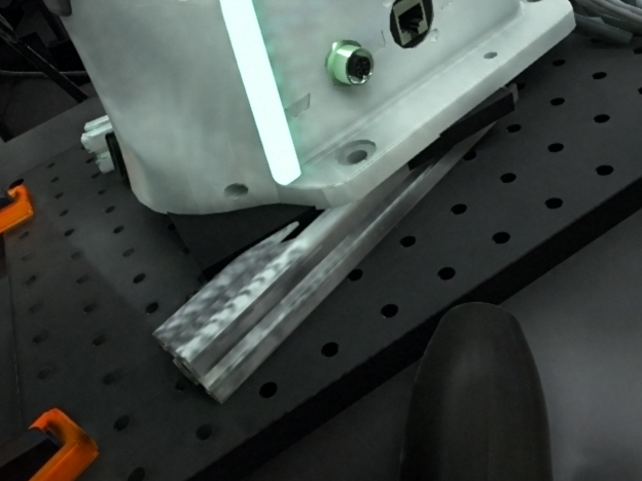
<question>Is it more than 110 cm from the camera to pixel (66, 135)? Return a boolean.</question>
<answer>False</answer>
<question>how far between pixel (158, 258) and pixel (66, 135)</question>
<answer>26.0 cm</answer>
<question>What's the camera depth reading for pixel (414, 33)?</question>
<answer>24.9 cm</answer>
<question>Using depth, how far is pixel (64, 352) from pixel (506, 369)?</question>
<answer>18.8 cm</answer>
